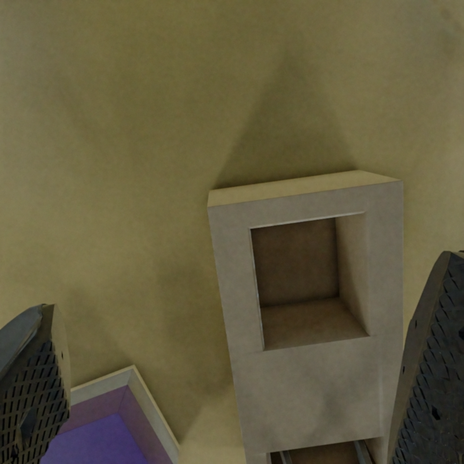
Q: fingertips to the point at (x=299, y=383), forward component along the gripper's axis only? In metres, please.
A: 0.033
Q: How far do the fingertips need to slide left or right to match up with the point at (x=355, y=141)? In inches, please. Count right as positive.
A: 2.2
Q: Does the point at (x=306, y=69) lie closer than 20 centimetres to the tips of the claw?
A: Yes.
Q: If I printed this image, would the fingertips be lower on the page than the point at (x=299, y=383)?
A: No.
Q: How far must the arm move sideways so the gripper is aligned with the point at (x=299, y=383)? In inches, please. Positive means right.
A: 1.1
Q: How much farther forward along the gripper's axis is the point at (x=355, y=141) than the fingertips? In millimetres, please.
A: 91
